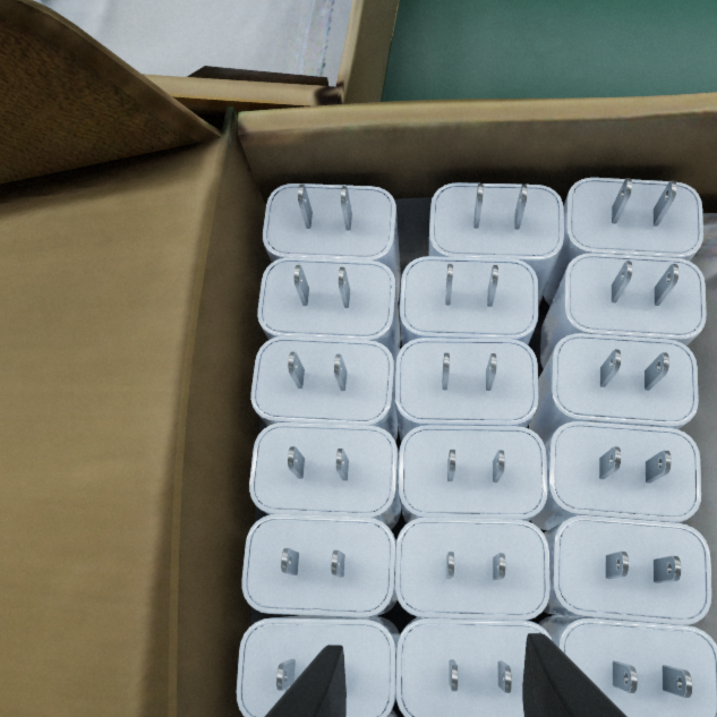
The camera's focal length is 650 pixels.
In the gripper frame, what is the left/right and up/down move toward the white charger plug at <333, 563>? left: 0.024 m / down: 0.013 m
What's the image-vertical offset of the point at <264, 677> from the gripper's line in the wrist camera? down: 0.046 m
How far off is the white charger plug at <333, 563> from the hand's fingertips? 0.056 m
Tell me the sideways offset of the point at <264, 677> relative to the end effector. left: 0.043 m
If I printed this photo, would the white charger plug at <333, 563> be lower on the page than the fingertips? no
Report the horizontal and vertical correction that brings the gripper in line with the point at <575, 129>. right: 0.042 m / up: 0.087 m
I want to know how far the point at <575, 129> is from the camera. 0.194 m
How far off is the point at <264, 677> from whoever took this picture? 0.170 m
